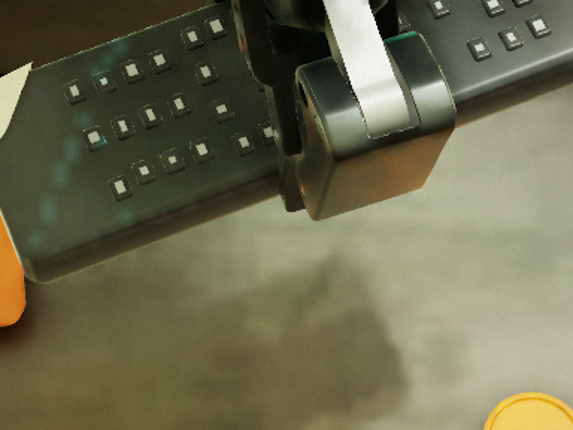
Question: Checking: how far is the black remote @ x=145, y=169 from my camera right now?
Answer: That's 51.2 centimeters.

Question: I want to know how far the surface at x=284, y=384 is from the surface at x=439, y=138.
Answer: Around 24.2 centimeters, point to point.

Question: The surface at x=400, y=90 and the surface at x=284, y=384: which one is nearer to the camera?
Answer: Looks like the surface at x=400, y=90.

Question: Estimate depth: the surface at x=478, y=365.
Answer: Estimated at 66.2 centimeters.

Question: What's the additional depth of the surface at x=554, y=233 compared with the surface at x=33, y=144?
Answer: It's 16.5 centimeters farther away.

